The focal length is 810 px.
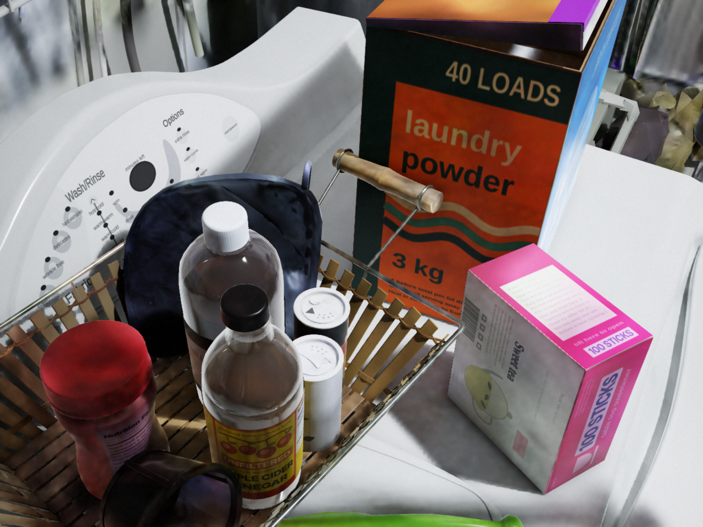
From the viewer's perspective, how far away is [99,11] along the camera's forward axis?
1094 millimetres

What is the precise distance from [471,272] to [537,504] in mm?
185

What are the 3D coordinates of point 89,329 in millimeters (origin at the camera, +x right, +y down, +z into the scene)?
(-172, 43, 529)

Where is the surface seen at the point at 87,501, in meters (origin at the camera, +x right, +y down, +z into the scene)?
(-0.188, 0.170, 0.576)

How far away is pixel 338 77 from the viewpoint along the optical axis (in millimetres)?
987

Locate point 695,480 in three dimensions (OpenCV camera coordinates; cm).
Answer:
(29.1, 18.4, 68.2)

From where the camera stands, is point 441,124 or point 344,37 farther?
point 344,37

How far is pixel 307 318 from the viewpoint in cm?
59.2

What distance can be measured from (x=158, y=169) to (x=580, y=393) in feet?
1.411

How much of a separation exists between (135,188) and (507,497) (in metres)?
0.413

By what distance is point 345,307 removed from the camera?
60.0 cm

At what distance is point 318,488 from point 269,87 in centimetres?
46.0

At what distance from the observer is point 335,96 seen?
983 mm

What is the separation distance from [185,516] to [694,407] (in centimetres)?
46.0

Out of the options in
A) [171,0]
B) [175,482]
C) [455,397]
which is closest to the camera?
[175,482]

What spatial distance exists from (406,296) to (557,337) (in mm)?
223

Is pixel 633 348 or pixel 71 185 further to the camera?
pixel 71 185

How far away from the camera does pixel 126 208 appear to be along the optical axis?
71.8 centimetres

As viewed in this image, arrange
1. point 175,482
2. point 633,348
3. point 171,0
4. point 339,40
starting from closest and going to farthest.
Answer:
point 175,482 < point 633,348 < point 339,40 < point 171,0

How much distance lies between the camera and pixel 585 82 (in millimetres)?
595

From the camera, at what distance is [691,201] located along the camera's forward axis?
91.0 centimetres

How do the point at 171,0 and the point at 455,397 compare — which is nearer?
the point at 455,397

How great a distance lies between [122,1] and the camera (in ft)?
3.545
